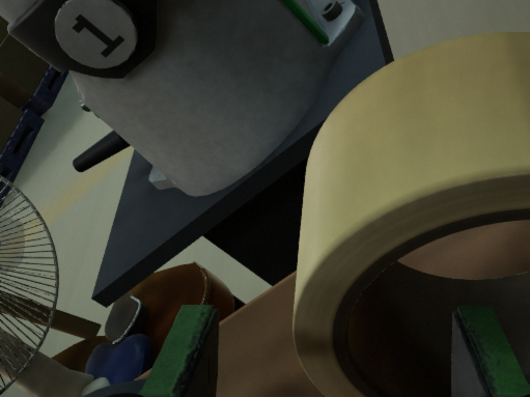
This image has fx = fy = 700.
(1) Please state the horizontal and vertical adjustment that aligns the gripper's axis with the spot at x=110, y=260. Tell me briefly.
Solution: Move 14.6 centimetres left and 8.8 centimetres down.
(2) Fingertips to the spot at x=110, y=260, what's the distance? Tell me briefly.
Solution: The spot at x=110, y=260 lies roughly 33.8 centimetres from the fingertips.
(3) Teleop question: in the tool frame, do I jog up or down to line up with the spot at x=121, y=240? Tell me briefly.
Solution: Shift down.
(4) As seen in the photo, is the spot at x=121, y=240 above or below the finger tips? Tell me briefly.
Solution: In the photo, the spot at x=121, y=240 is above the finger tips.
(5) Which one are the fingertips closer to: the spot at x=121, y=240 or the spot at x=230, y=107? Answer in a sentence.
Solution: Out of the spot at x=121, y=240 and the spot at x=230, y=107, the TCP is closer to the spot at x=230, y=107.
